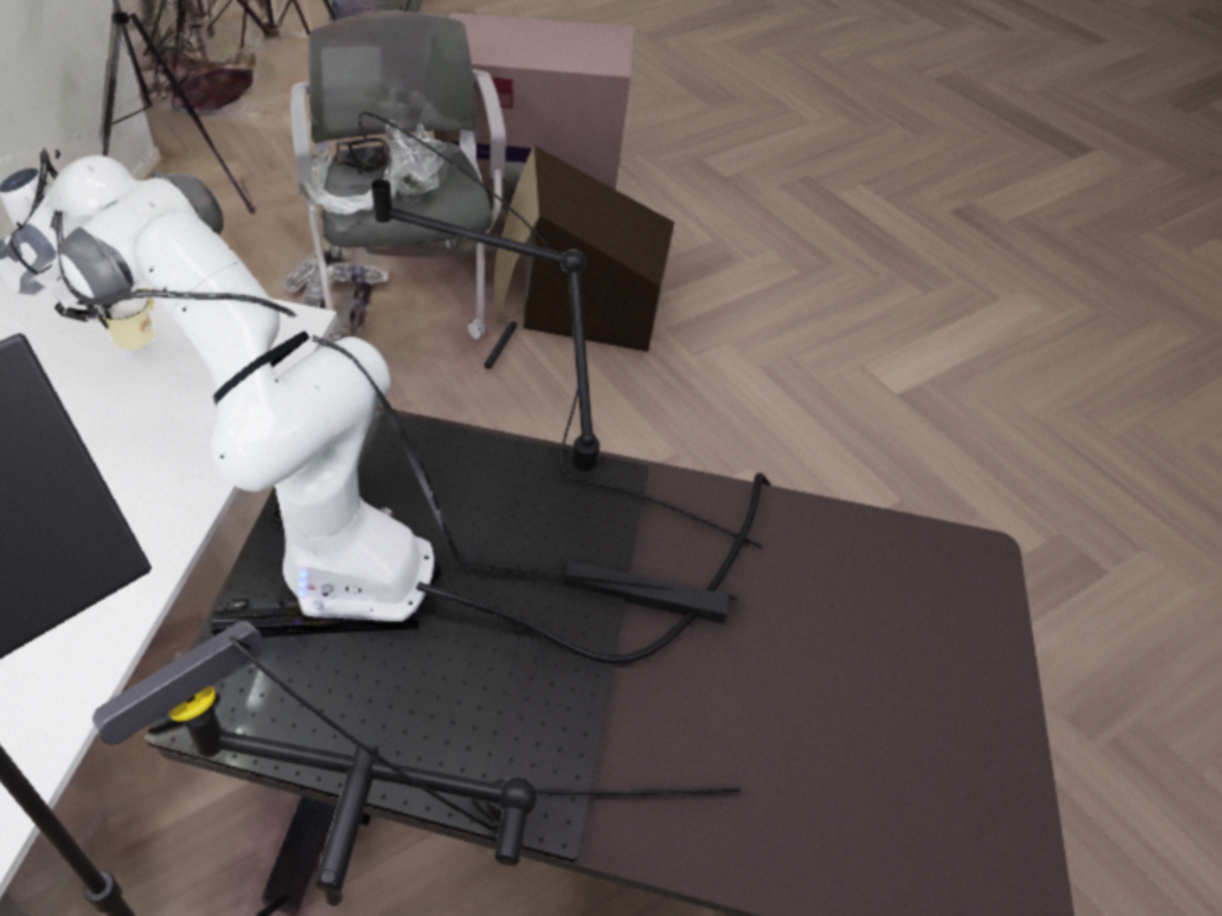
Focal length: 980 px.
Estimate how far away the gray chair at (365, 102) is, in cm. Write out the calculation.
Real span: about 59.2 cm
Opposite edges: (291, 100), (499, 106)
Span in pixels = sqrt((499 - 291)^2 + (106 - 100)^2) = 208 px
Depth = focal length * real span / span in pixels = 980 * 59.2 / 208 = 278.9 cm
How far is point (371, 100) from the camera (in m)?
2.902
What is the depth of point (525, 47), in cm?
303.8
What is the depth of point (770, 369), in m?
2.964
